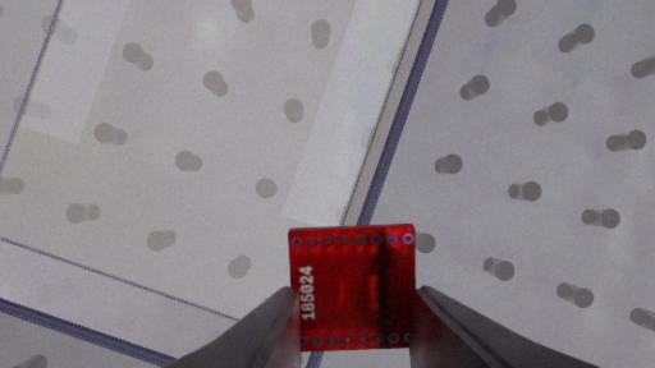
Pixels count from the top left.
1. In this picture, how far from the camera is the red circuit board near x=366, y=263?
0.105 m
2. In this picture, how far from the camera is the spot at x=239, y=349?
0.063 m
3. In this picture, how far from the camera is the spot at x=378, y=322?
0.108 m
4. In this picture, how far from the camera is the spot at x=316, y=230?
0.104 m
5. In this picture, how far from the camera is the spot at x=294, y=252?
0.105 m
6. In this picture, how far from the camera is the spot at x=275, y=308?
0.084 m
